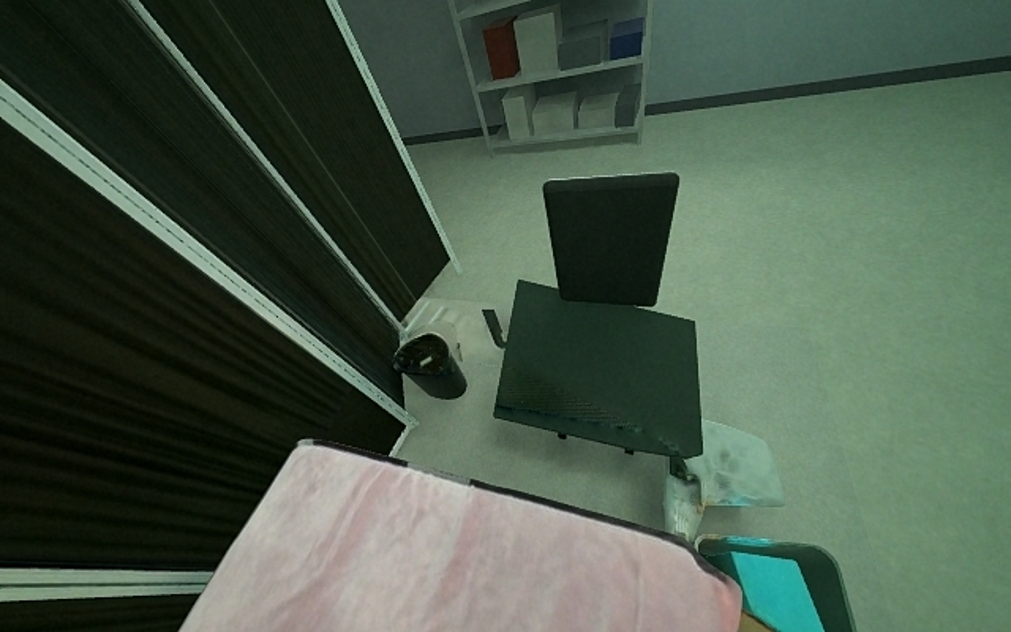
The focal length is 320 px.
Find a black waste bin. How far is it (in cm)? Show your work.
Position in the image: (425, 361)
Endpoints: (406, 341), (465, 390)
Size in the image = √((465 − 406)² + (390 − 341)²) = 77 px
Real size ≈ 33.6 cm
Distance from the camera = focal length × real size ÷ size in the image = 320 × 33.6 ÷ 77 = 139.6 cm
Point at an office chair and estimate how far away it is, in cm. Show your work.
Position in the image: (612, 242)
Endpoints: (579, 177), (597, 442)
Size in the image = √((597 − 579)² + (442 − 177)²) = 266 px
Real size ≈ 63.5 cm
Distance from the camera = focal length × real size ÷ size in the image = 320 × 63.5 ÷ 266 = 76.4 cm
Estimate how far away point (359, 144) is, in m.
1.252
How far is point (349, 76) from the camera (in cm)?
114.8
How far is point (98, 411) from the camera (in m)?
0.576
